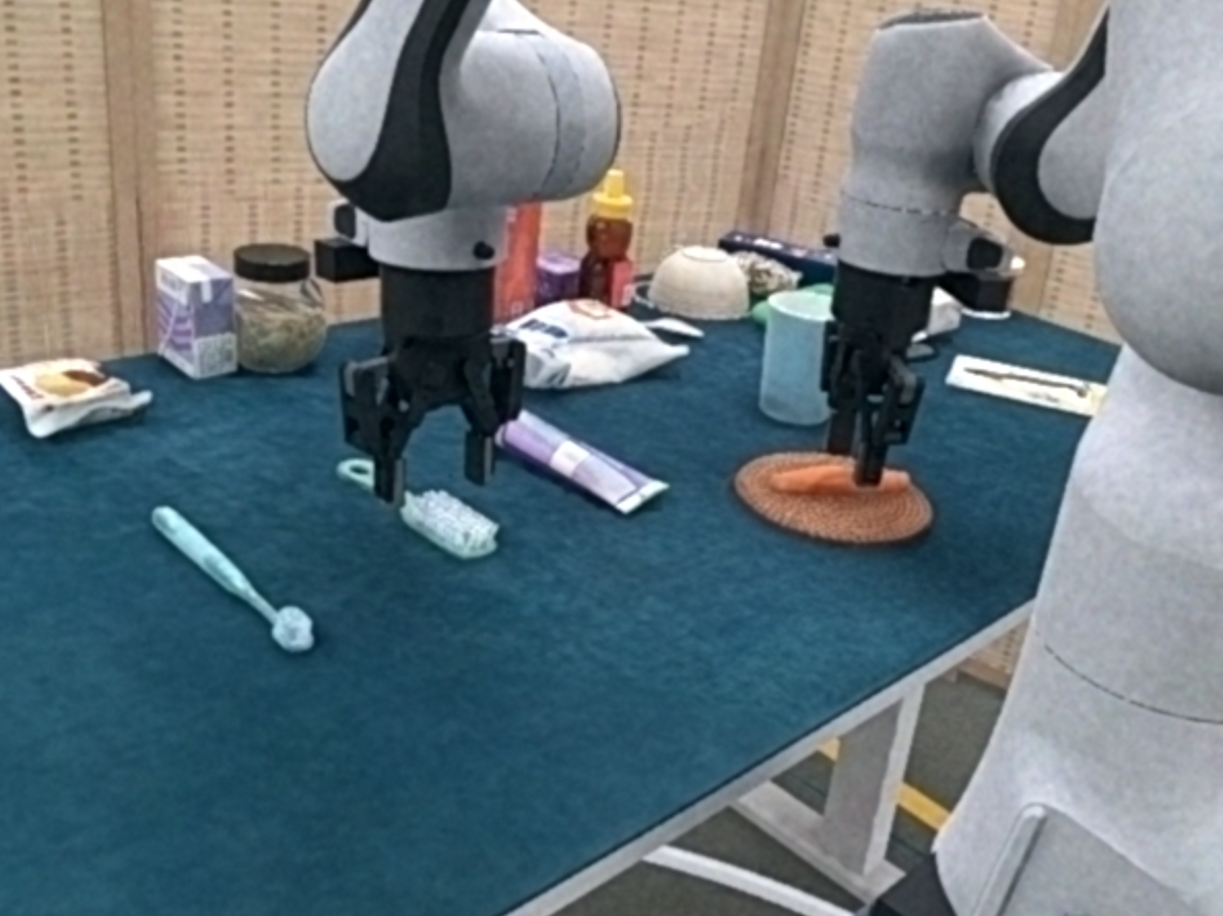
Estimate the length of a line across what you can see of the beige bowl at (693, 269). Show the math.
Actual size ~ 10.3 cm
Edges: (655, 274), (746, 287)
Apparent size = sqrt((746 - 655)**2 + (287 - 274)**2) = 92 px
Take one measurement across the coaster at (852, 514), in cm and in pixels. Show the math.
Actual size ~ 15.5 cm
Edges: (736, 483), (932, 515)
Apparent size = sqrt((932 - 736)**2 + (515 - 483)**2) = 199 px
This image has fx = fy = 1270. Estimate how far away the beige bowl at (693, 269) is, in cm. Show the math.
Depth = focal length * actual size / apparent size = 1270 * 10.3 / 92 = 142.2 cm
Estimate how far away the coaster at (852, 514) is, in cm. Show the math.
Depth = focal length * actual size / apparent size = 1270 * 15.5 / 199 = 98.9 cm
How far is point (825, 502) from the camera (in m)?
0.991
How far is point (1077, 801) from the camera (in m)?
0.523
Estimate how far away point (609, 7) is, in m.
1.931
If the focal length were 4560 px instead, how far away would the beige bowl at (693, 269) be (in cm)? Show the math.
Depth = focal length * actual size / apparent size = 4560 * 10.3 / 92 = 510.5 cm
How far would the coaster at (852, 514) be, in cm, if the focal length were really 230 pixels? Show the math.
Depth = focal length * actual size / apparent size = 230 * 15.5 / 199 = 17.9 cm
